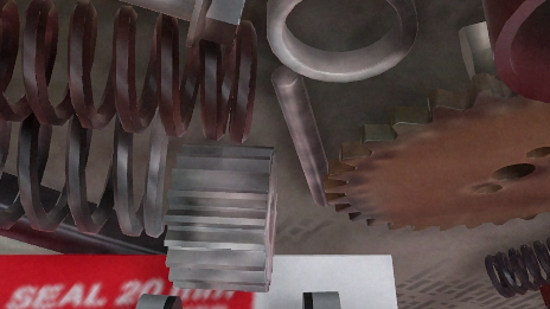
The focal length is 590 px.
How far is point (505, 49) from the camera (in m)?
0.066
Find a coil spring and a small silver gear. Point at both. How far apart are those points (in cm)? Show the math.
Coil spring: at (78, 135), depth ≈ 9.5 cm
Small silver gear: at (221, 237), depth ≈ 10.1 cm
Gap in the image plane ≈ 2.8 cm
Depth gap = 10.1 - 9.5 = 0.6 cm
Total distance = sqrt(gap in the image plane^2 + depth gap^2) = sqrt(2.8^2 + 0.6^2) = 2.9 cm
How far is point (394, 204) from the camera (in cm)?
12.2
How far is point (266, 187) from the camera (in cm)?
10.4
